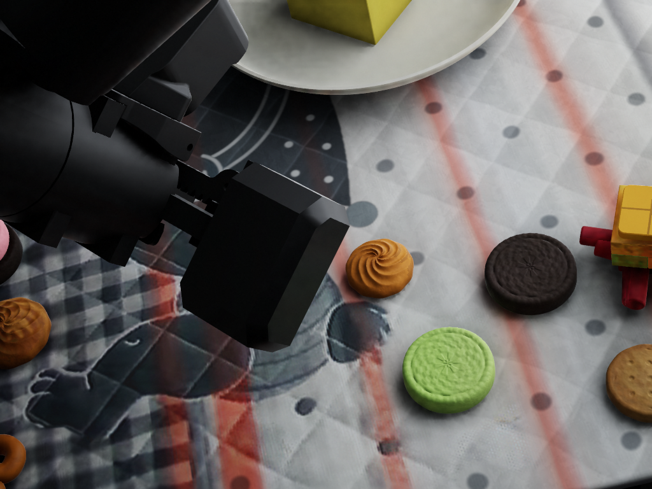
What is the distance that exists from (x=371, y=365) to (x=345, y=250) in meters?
0.07

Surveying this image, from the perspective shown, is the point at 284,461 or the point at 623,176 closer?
the point at 284,461

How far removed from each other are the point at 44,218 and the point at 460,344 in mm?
209

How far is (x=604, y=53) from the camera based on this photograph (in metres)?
0.68

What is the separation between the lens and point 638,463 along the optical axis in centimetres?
52.6

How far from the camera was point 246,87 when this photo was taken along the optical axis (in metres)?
0.70

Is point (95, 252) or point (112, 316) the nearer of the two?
point (95, 252)

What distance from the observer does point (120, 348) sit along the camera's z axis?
608mm

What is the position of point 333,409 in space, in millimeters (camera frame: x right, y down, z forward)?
(4, 75, 567)

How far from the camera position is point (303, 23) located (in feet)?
2.37

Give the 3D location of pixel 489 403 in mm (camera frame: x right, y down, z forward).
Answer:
(73, 71, 555)

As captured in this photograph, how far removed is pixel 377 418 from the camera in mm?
560

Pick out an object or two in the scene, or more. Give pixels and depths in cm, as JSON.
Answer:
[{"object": "orange cookie", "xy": [377, 269], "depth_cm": 59.8}, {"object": "green round disc", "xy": [447, 384], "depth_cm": 55.3}, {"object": "dark chocolate cookie", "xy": [509, 276], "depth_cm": 58.3}]

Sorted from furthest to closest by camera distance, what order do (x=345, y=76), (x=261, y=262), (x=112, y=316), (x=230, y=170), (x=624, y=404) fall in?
(x=345, y=76), (x=112, y=316), (x=624, y=404), (x=230, y=170), (x=261, y=262)

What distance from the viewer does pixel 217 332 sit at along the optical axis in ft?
1.98

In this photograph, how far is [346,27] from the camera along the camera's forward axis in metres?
0.70

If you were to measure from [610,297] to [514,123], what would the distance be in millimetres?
121

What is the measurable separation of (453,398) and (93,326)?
187 millimetres
